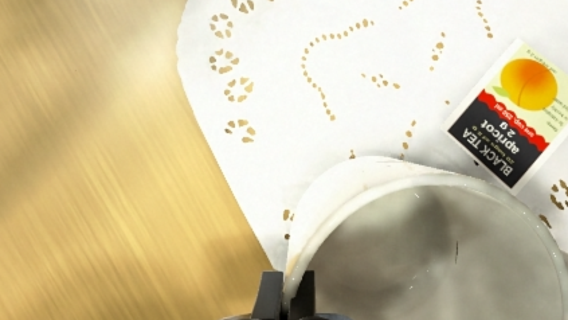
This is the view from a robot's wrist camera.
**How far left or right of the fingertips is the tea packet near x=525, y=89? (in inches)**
right: 4.6 in

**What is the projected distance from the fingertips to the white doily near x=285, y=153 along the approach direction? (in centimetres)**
7.9 cm

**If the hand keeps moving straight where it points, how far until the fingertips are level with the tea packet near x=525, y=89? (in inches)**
3.5 in

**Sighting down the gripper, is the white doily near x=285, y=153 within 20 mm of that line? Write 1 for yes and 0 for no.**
0

